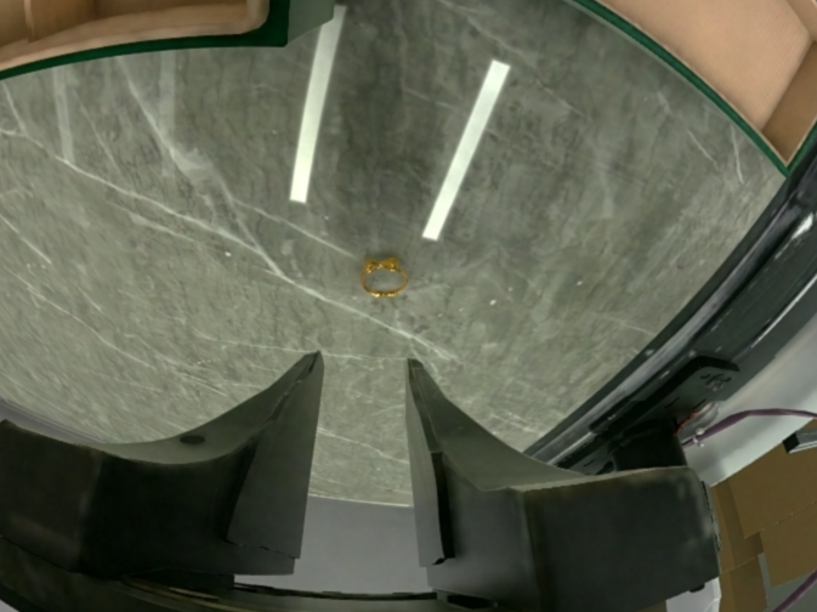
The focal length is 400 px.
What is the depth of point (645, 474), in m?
0.03
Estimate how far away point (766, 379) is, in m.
0.25
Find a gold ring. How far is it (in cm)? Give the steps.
Location: (369, 267)
Endpoints: (360, 277), (407, 277)
Size in the image = 407 - 360 = 47 px
Physical size ~ 2.0 cm
Depth = focal length * physical size / size in the image = 400 * 2.0 / 47 = 17.0 cm
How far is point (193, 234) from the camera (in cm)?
16.1
